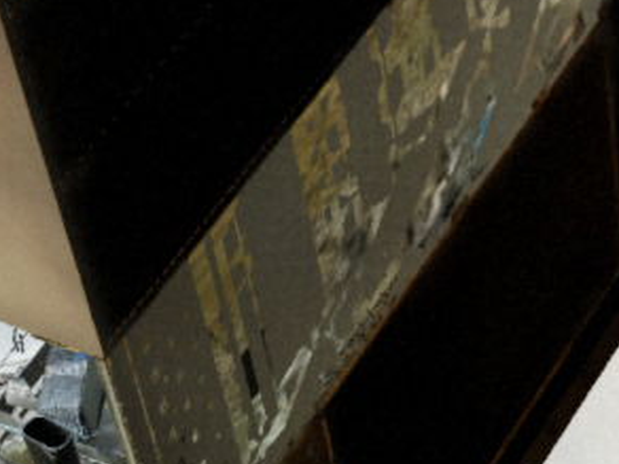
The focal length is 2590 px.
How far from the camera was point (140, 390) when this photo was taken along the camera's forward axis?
3.92 meters

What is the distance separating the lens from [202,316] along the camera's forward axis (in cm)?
401.7

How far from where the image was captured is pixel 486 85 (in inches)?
186.81

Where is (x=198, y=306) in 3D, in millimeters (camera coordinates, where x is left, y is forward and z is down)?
(172, 3995, 115)

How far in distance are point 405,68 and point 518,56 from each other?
1.351 ft

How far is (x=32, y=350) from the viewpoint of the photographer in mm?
4623

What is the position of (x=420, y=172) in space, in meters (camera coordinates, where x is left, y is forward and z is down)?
(-0.196, 4.558, -0.105)

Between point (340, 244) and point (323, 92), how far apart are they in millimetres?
327

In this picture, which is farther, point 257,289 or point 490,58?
point 490,58

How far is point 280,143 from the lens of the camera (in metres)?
4.08

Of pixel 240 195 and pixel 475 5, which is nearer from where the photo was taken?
pixel 240 195

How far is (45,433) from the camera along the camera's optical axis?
4.25 metres

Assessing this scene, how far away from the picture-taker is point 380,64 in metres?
4.30

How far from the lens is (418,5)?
4410 millimetres

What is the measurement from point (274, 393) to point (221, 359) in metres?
0.18

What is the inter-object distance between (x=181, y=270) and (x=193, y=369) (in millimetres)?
200

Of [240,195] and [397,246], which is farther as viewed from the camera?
[397,246]
